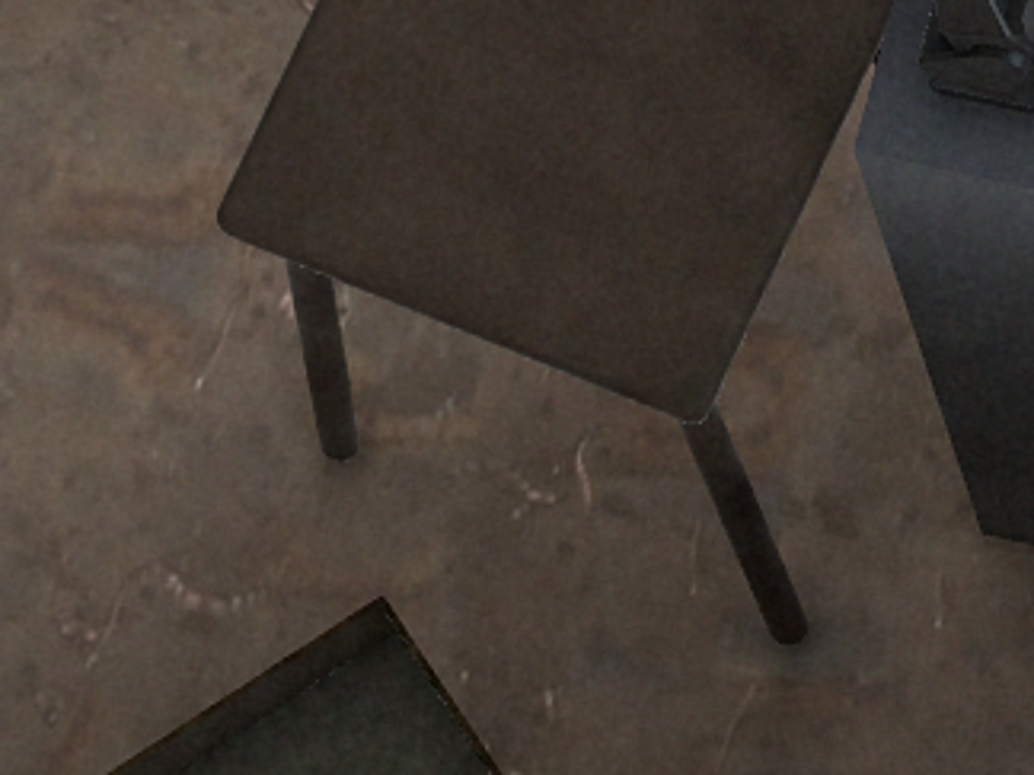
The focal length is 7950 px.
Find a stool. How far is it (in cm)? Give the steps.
Location: (550, 145)
Edge pixels: (230, 239), (756, 311)
Size in pixels = sqrt((756 - 230)^2 + (311 - 239)^2) = 531 px
Physical size ≈ 33.7 cm
Depth = focal length * physical size / size in pixels = 7950 * 33.7 / 531 = 504.5 cm
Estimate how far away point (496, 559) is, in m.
5.44
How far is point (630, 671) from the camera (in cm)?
541.8
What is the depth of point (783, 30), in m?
4.98
